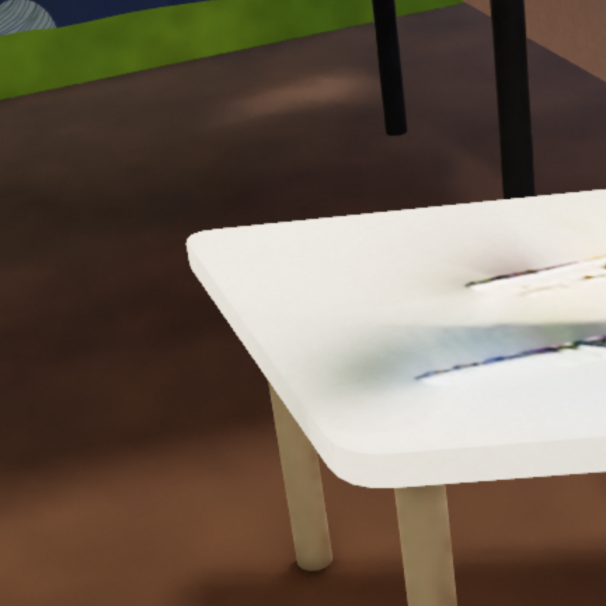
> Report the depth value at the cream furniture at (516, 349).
0.74 m.
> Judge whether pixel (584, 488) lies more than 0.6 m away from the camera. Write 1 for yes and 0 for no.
1
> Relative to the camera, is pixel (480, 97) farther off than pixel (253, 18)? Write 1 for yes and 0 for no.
0
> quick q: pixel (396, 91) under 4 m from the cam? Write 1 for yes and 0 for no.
1
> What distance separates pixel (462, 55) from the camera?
2.03 m.
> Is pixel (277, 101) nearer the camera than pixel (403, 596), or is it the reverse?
Pixel (403, 596).
